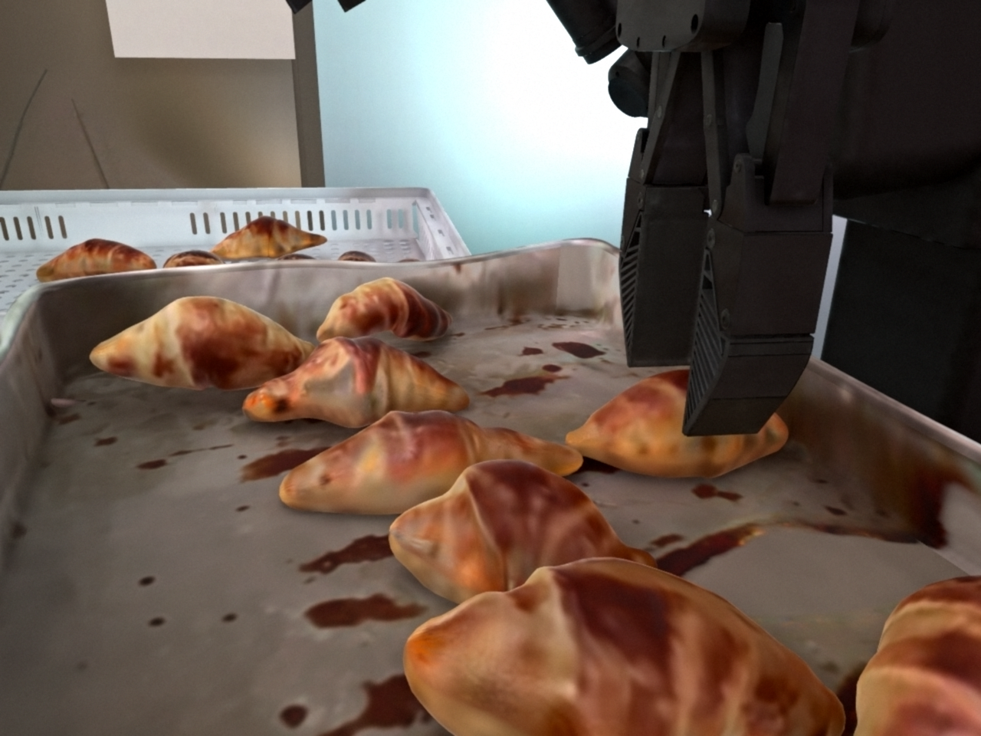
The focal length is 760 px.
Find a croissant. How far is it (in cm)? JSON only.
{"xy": [191, 324], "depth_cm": 31.2}
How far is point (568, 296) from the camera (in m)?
0.45
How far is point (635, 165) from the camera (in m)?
0.29
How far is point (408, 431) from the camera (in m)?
0.26
